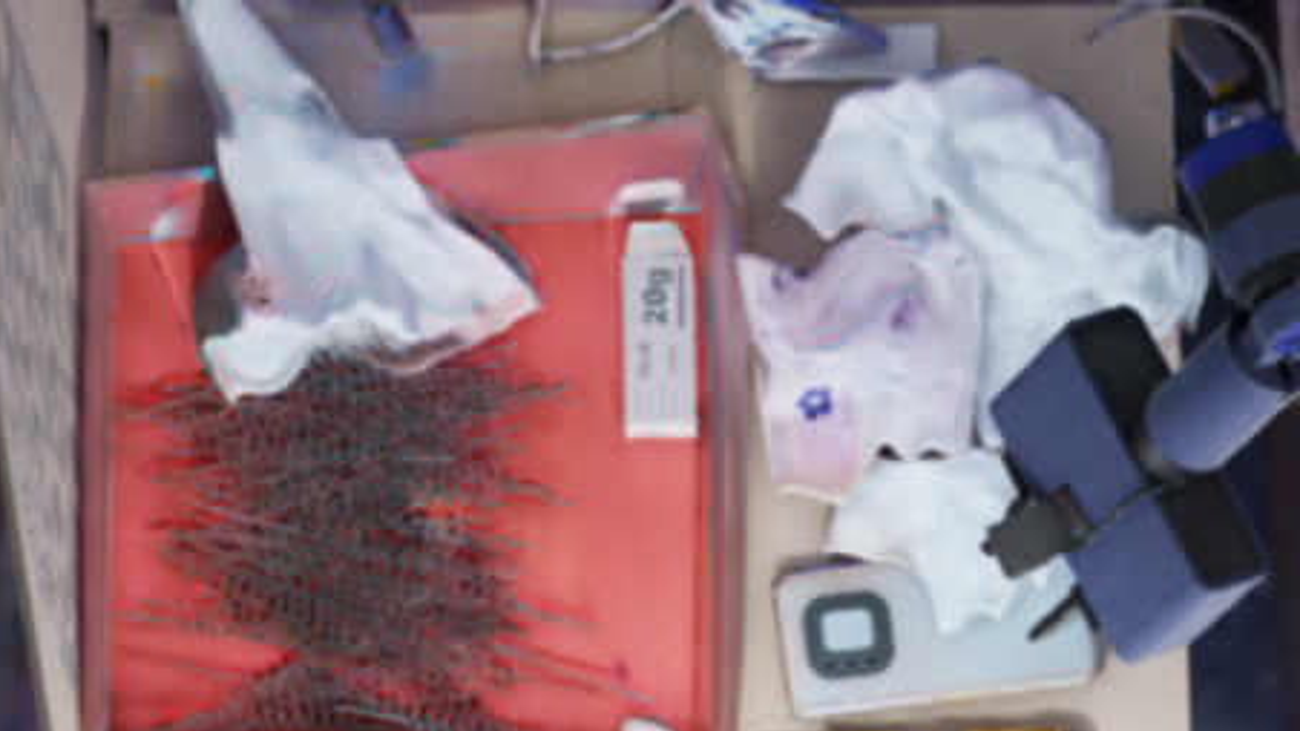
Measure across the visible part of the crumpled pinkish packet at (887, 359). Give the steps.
True size ≈ 11.7 cm
Endpoints: (757, 384), (974, 344)
Apparent size = √((974 - 757)² + (384 - 344)²) = 221 px
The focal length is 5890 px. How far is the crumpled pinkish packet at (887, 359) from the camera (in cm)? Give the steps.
Depth = focal length · true size / apparent size = 5890 · 11.7 / 221 = 311.8 cm
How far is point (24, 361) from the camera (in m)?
2.896
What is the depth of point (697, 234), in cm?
317.0
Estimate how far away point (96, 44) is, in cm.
329.9
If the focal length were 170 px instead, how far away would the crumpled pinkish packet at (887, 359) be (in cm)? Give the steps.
Depth = focal length · true size / apparent size = 170 · 11.7 / 221 = 9.0 cm
